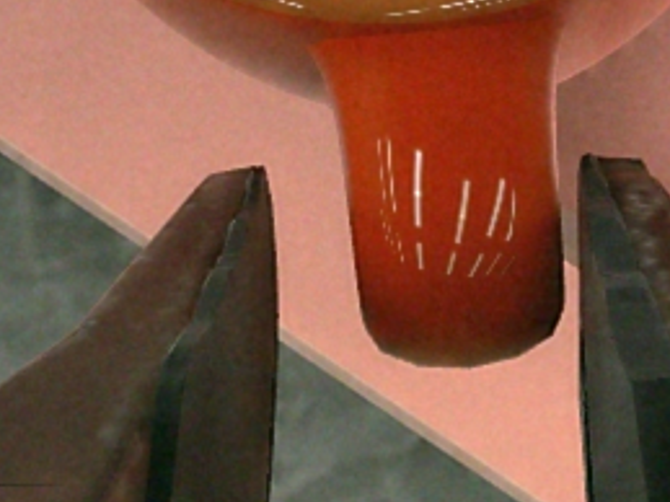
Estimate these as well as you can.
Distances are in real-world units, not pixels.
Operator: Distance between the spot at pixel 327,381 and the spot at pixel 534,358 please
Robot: 1.9 inches
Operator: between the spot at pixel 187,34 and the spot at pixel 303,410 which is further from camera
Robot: the spot at pixel 303,410
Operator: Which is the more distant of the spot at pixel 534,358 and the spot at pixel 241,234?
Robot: the spot at pixel 534,358
